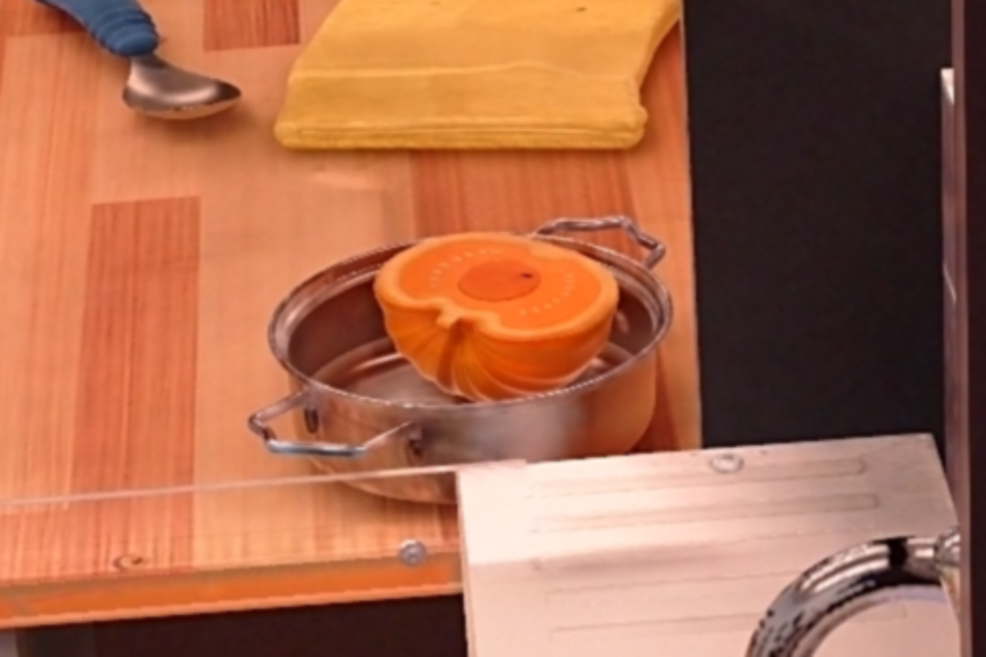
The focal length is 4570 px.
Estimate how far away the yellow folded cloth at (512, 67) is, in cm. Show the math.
Physical span ≈ 10.3 cm
Opposite edges: (292, 67), (646, 67)
Apparent span = 646 − 292 = 354 px
Distance from the camera = focal length × physical span / apparent span = 4570 × 10.3 / 354 = 133.0 cm
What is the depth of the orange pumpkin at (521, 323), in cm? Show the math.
Physical span ≈ 5.9 cm
Opposite edges: (375, 294), (606, 341)
Apparent span = √((606 − 375)² + (341 − 294)²) = 236 px
Distance from the camera = focal length × physical span / apparent span = 4570 × 5.9 / 236 = 114.2 cm
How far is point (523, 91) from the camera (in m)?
1.295
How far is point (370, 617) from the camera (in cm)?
109.2
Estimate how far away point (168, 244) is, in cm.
124.7
